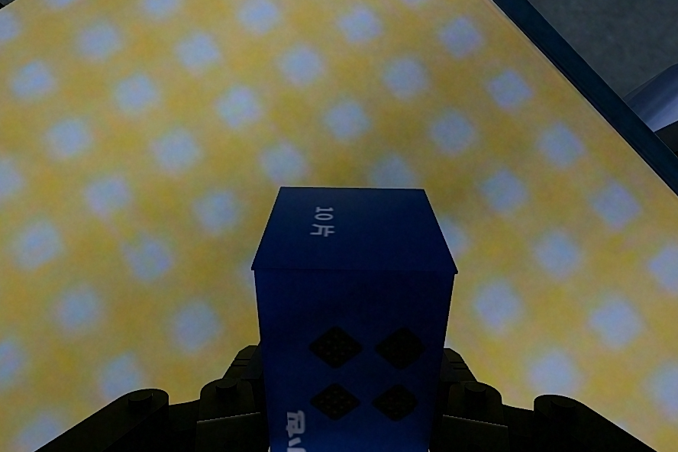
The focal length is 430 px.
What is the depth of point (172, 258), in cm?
29.8
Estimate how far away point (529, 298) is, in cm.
29.3
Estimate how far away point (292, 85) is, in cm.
32.7
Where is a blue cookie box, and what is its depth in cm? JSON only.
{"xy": [343, 306], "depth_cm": 9.9}
